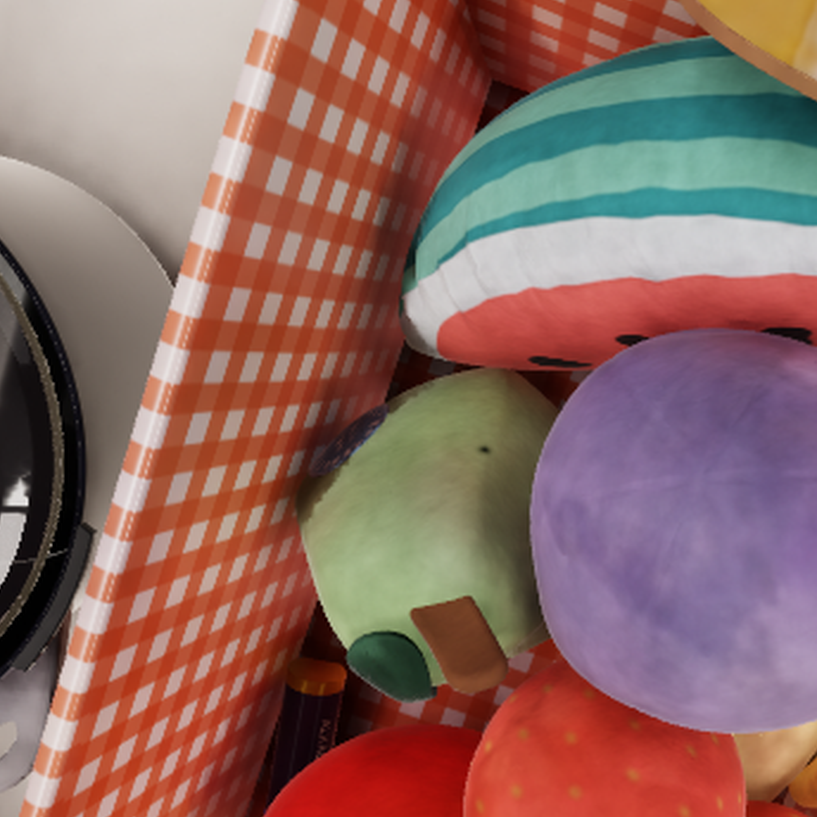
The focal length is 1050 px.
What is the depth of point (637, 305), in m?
0.171
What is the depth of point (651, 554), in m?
0.143
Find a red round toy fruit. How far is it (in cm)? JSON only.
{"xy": [561, 811], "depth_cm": 16.8}
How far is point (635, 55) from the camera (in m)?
0.170
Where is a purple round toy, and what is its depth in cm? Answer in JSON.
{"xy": [680, 602], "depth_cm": 14.3}
